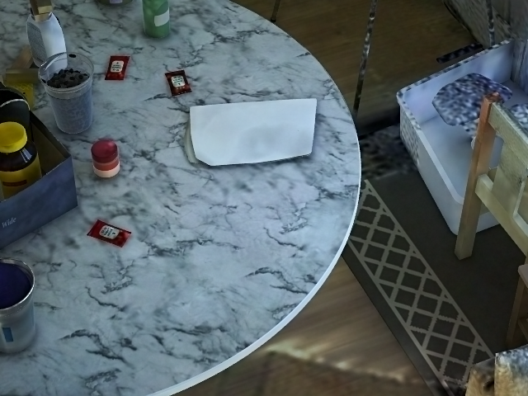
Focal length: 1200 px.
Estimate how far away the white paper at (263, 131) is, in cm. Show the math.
Actual span ≈ 22.7 cm
Opposite edges: (184, 137), (314, 128)
Apparent span = √((314 − 184)² + (137 − 128)²) = 130 px
Distance = focal length × actual span / apparent span = 1200 × 22.7 / 130 = 209.5 cm
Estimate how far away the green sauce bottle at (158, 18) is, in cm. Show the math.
Actual span ≈ 4.7 cm
Opposite edges: (143, 19), (168, 18)
Apparent span = √((168 − 143)² + (19 − 18)²) = 25 px
Distance = focal length × actual span / apparent span = 1200 × 4.7 / 25 = 225.6 cm
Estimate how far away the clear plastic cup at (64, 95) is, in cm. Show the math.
Actual span ≈ 13.7 cm
Opposite edges: (63, 131), (67, 52)
Apparent span = √((67 − 63)² + (131 − 52)²) = 79 px
Distance = focal length × actual span / apparent span = 1200 × 13.7 / 79 = 208.1 cm
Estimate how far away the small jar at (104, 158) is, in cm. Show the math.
Actual span ≈ 6.7 cm
Opposite edges: (102, 140), (108, 179)
Apparent span = √((108 − 102)² + (179 − 140)²) = 39 px
Distance = focal length × actual span / apparent span = 1200 × 6.7 / 39 = 206.2 cm
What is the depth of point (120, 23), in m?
2.30
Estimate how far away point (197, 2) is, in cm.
234.9
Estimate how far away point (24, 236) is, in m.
1.93
